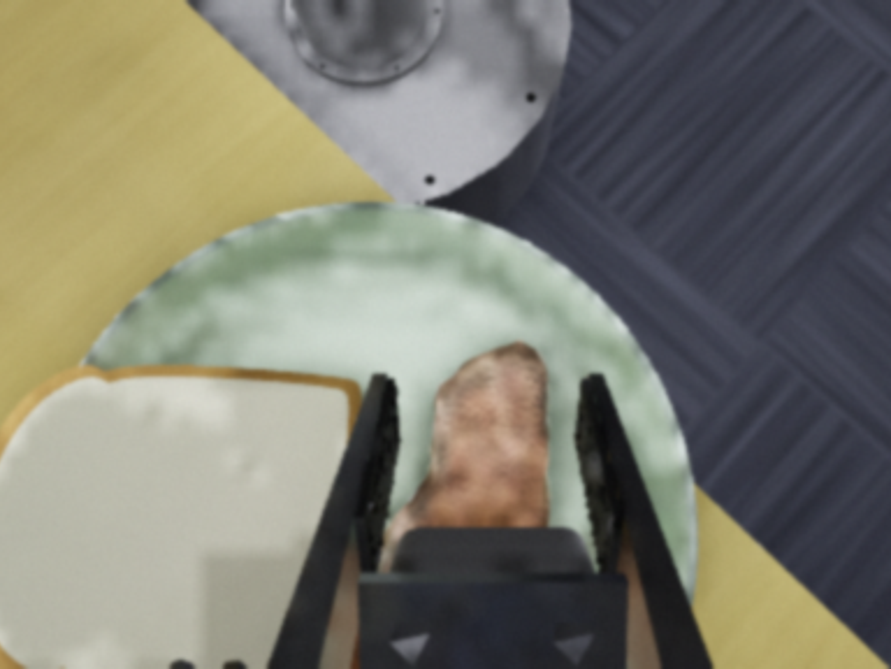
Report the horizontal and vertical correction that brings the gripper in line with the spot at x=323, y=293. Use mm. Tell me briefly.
Slide 61 millimetres to the left and 1 millimetre up.
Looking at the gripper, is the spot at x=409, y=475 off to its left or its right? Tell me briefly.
That's left.
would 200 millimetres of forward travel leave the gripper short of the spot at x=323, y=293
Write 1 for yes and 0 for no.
0
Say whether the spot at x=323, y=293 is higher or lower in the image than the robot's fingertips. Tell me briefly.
In the image, the spot at x=323, y=293 appears higher than the robot's fingertips.
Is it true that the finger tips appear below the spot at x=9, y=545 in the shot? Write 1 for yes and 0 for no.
0.
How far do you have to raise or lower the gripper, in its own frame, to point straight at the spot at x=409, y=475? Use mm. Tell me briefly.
Move the gripper 51 millimetres down.
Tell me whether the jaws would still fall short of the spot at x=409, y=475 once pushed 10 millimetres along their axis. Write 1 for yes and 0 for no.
1
